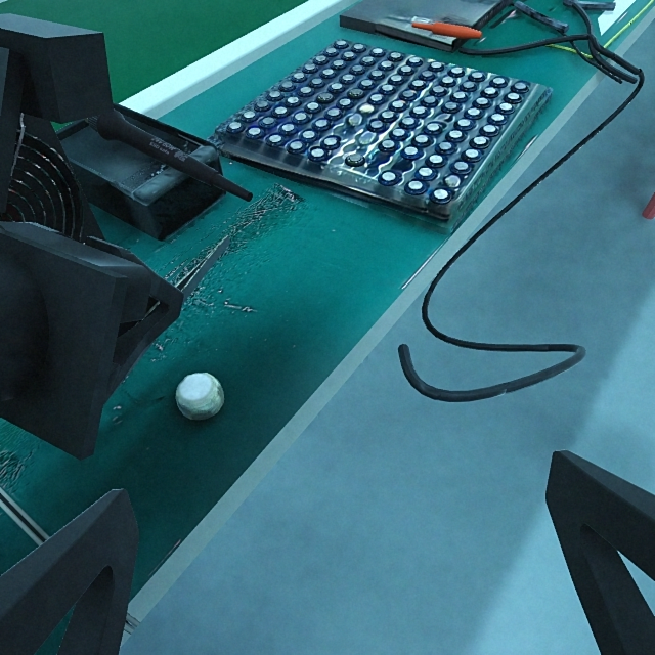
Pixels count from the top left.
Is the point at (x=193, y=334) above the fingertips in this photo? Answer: yes
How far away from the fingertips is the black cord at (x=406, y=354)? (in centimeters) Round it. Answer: 14cm
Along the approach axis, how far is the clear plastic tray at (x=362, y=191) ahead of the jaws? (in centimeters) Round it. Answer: 32cm
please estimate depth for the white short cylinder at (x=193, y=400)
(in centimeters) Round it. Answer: 28cm
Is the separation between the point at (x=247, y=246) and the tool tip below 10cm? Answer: no
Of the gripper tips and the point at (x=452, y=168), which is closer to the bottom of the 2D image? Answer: the gripper tips
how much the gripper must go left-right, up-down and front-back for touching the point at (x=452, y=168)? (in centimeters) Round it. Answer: right by 10cm, up by 0cm, forward by 32cm
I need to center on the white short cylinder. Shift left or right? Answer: left
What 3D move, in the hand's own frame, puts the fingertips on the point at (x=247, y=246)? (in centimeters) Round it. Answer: left by 5cm, down by 4cm, forward by 28cm
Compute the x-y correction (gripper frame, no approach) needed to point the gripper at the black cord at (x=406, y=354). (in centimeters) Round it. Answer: right by 4cm, down by 4cm
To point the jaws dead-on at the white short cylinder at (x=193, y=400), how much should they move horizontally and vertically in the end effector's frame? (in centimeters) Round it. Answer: left by 7cm, down by 8cm
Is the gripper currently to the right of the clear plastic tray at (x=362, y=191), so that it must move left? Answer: no
